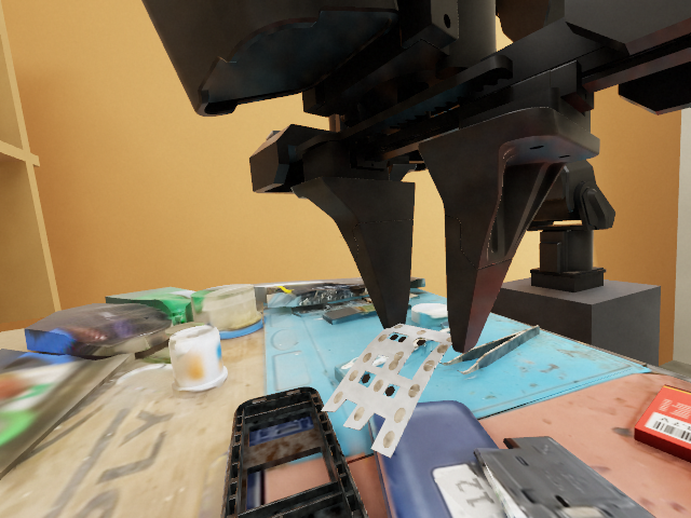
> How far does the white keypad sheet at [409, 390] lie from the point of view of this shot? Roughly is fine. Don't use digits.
Nine centimetres.
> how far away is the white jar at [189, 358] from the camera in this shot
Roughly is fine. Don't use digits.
Twenty centimetres.
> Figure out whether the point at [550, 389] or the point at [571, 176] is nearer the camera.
The point at [550, 389].
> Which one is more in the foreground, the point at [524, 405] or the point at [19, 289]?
The point at [524, 405].
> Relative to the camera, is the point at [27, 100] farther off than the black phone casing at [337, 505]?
Yes.
